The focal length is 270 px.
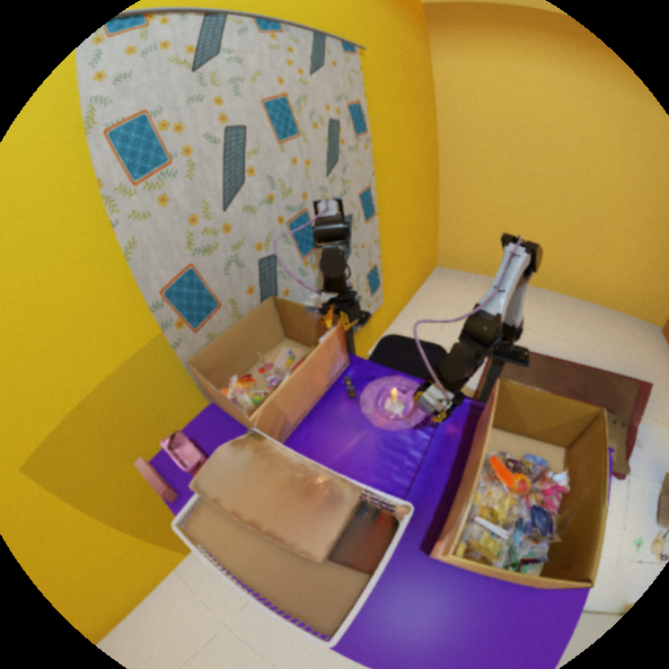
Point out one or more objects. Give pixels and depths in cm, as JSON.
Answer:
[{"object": "pink basket", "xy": [185, 459], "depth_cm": 59.0}, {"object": "white plastic basket", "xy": [264, 542], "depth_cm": 38.7}, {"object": "cardboard box", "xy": [547, 423], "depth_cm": 50.2}]

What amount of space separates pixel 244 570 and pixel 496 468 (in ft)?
1.784

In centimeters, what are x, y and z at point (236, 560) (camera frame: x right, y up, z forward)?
(-18.6, -41.4, 35.7)

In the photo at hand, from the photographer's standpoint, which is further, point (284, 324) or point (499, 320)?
point (284, 324)

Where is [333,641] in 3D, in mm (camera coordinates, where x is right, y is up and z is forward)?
(-8, -470, 223)

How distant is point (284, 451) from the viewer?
0.522 m

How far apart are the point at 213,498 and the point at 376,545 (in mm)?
326

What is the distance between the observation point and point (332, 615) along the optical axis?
0.890 ft

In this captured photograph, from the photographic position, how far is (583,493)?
1.061 feet

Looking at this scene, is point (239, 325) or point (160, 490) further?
point (239, 325)

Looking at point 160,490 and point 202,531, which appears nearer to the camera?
point 202,531

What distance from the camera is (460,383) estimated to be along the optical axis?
1.785 feet

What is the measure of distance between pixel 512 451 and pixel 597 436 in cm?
23.1

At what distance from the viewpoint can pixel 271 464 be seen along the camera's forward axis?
49.8 centimetres

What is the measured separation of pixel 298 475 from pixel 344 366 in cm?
44.0

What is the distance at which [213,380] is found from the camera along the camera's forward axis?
2.649 ft

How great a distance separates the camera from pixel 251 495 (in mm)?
444

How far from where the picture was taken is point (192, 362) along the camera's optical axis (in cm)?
72.7
